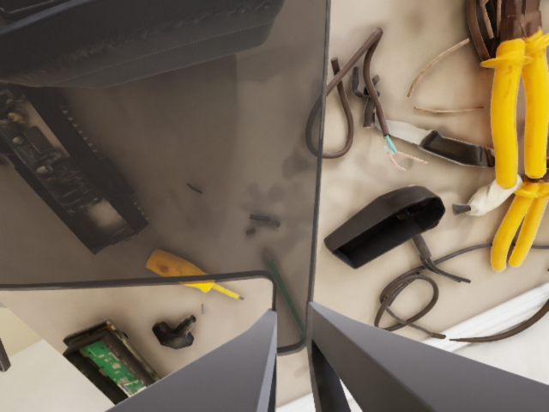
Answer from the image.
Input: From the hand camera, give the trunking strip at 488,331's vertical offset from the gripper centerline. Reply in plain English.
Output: Roughly 168 millimetres down.
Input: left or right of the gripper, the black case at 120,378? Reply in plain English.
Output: Going by the photo, left.
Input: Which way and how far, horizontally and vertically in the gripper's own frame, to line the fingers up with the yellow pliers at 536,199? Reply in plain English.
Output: The alignment correction needed for the yellow pliers at 536,199 in the gripper's frame is 286 millimetres to the right and 23 millimetres up.
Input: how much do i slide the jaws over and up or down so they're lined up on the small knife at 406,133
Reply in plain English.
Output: Go 125 millimetres to the right and 92 millimetres up.
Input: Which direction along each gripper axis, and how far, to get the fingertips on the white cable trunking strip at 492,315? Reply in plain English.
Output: In the end effector's own frame, reaching the white cable trunking strip at 492,315 takes a move of 295 millimetres to the right, 143 millimetres down and 230 millimetres forward.
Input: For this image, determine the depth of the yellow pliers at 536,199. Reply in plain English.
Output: Around 277 millimetres.
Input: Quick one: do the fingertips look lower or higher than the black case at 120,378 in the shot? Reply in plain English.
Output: In the shot, the fingertips appear higher than the black case at 120,378.
